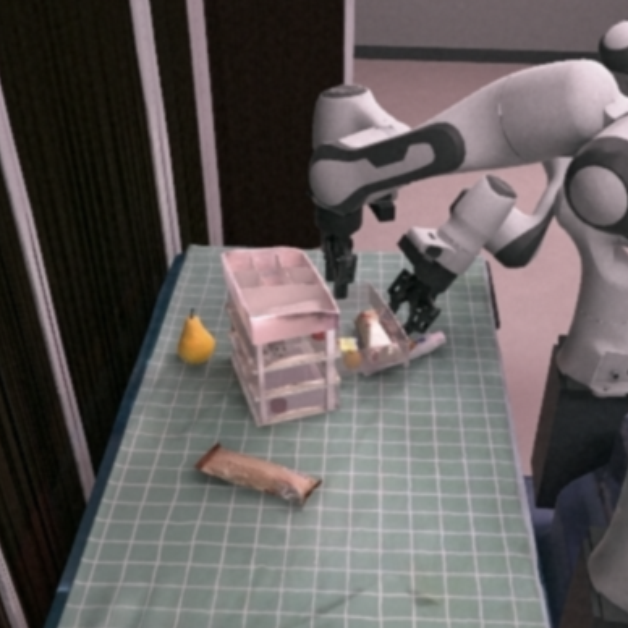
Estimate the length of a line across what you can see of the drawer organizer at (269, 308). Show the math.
Physical size ~ 30.7 cm
Opposite edges: (298, 249), (333, 410)
Apparent size = sqrt((333 - 298)**2 + (410 - 249)**2) = 165 px
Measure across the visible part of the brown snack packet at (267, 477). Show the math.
Physical size ~ 19.1 cm
Opposite edges: (203, 455), (311, 493)
Apparent size = sqrt((311 - 203)**2 + (493 - 455)**2) = 114 px
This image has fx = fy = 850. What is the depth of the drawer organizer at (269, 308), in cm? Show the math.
Depth = focal length * physical size / apparent size = 850 * 30.7 / 165 = 158.2 cm
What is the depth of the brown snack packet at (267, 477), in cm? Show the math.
Depth = focal length * physical size / apparent size = 850 * 19.1 / 114 = 142.4 cm
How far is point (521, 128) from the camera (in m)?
0.98
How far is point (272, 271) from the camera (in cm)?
159.0
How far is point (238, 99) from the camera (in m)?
2.47
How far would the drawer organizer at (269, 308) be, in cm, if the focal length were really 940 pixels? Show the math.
Depth = focal length * physical size / apparent size = 940 * 30.7 / 165 = 174.9 cm
